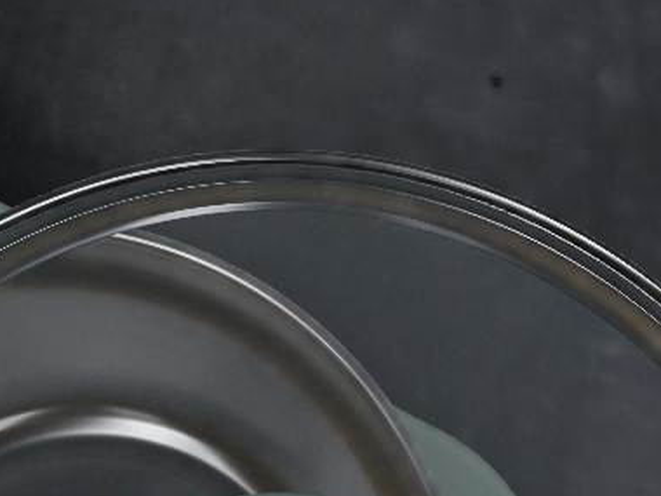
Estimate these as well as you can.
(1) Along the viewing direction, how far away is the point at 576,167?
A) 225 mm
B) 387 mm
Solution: B
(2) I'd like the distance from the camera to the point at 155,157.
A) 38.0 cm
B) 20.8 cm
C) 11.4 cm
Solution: A
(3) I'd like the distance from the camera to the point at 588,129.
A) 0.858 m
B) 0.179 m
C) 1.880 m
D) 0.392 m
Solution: D
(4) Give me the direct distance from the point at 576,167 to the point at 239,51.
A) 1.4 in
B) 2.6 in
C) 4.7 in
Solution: C
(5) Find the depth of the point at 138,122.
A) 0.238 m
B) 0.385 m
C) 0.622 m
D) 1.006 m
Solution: B
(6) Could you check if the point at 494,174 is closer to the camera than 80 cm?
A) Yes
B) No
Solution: A
